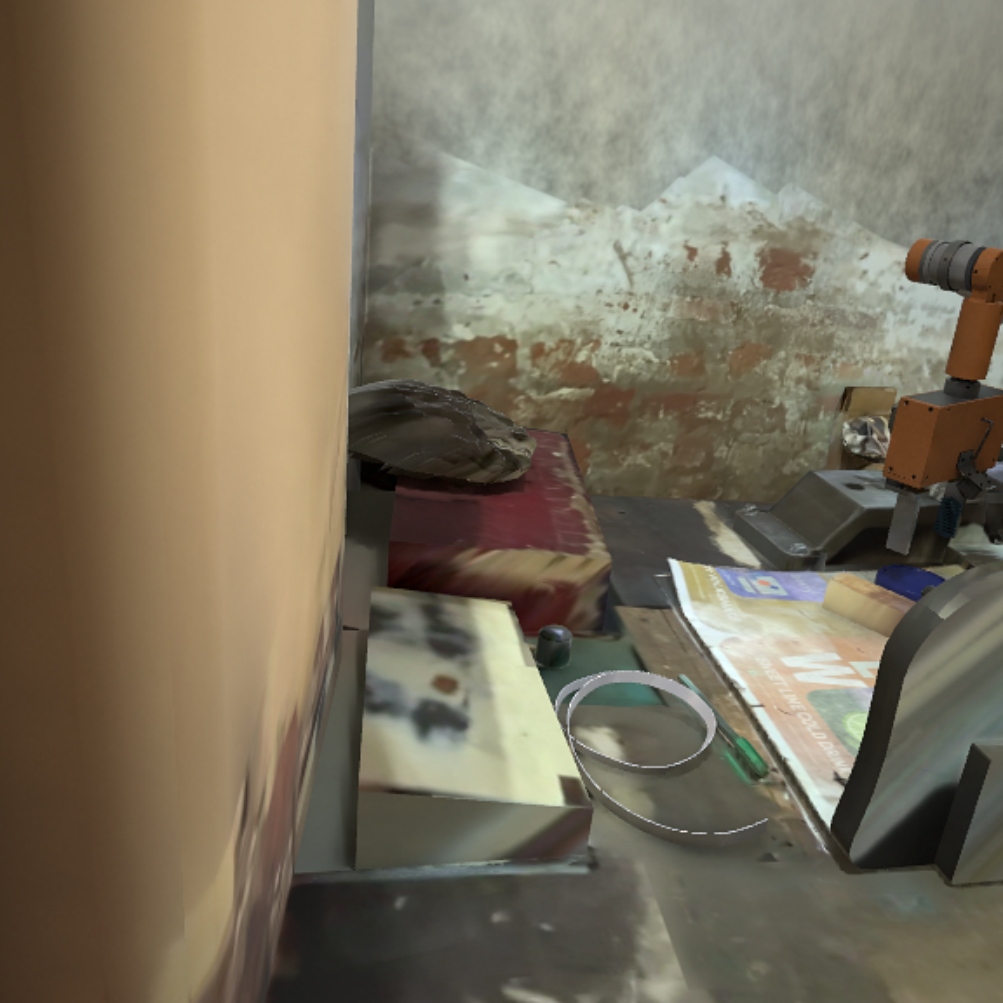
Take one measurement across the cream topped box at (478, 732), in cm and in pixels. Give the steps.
True size ≈ 15.5 cm
Edges: (362, 726), (564, 737)
Apparent size = √((564 − 362)² + (737 − 726)²) = 202 px
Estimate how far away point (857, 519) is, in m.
1.134
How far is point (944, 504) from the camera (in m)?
1.077
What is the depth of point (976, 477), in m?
0.996
